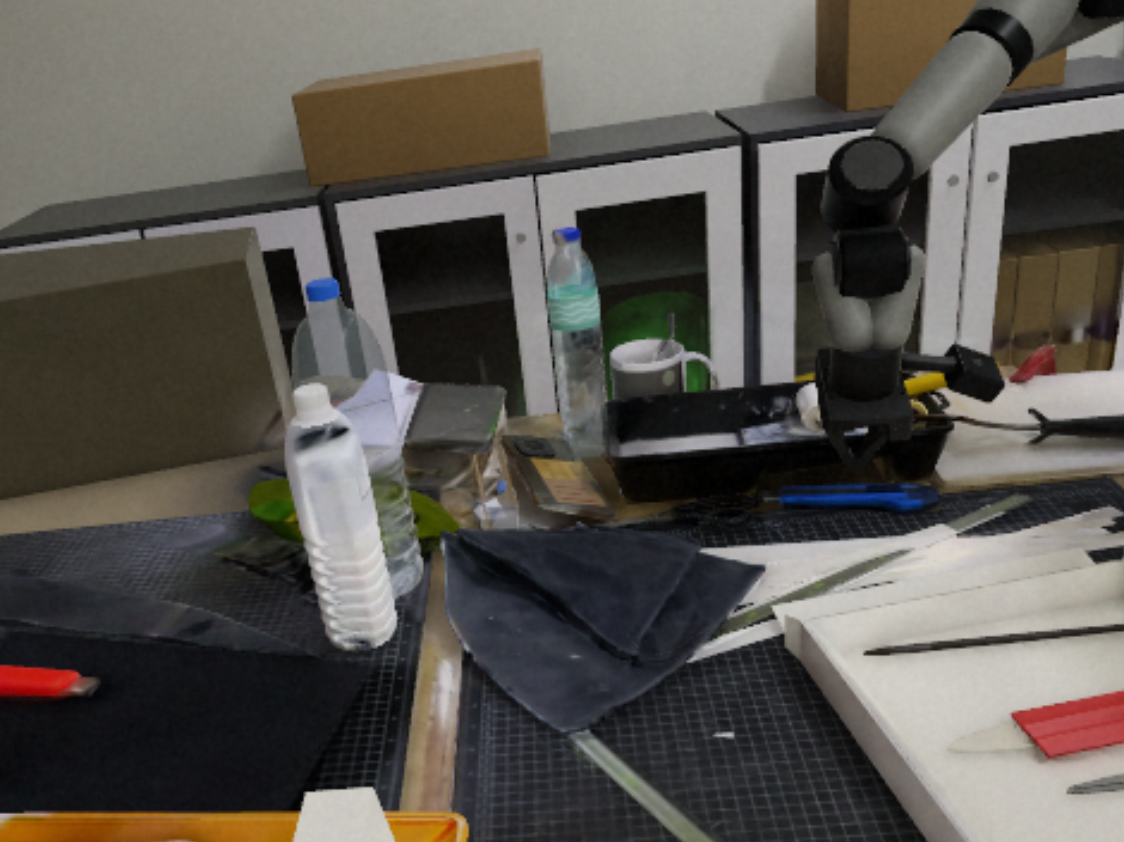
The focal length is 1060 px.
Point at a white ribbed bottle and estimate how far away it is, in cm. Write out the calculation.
Pixel: (312, 462)
Edges: (303, 536), (377, 519)
Size in the image = √((377 − 303)² + (536 − 519)²) = 76 px
Actual size ≈ 6.0 cm
Distance = focal length × actual size / size in the image = 1060 × 6.0 / 76 = 83.7 cm
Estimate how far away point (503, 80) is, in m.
2.29
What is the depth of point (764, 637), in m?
0.84
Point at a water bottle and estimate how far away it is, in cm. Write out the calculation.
Pixel: (579, 381)
Edges: (567, 227), (585, 456)
Size in the image = √((585 − 567)² + (456 − 227)²) = 230 px
Actual size ≈ 24.8 cm
Distance = focal length × actual size / size in the image = 1060 × 24.8 / 230 = 114.3 cm
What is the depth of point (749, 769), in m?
0.71
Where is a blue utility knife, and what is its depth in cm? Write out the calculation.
Pixel: (886, 498)
Edges: (758, 498), (939, 498)
Size in the image = 939 − 758 = 181 px
Actual size ≈ 16.0 cm
Distance = focal length × actual size / size in the image = 1060 × 16.0 / 181 = 93.7 cm
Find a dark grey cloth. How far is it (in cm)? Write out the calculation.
Pixel: (544, 637)
Edges: (457, 634), (726, 618)
Size in the image = √((726 − 457)² + (634 − 618)²) = 269 px
Actual size ≈ 21.8 cm
Distance = focal length × actual size / size in the image = 1060 × 21.8 / 269 = 85.9 cm
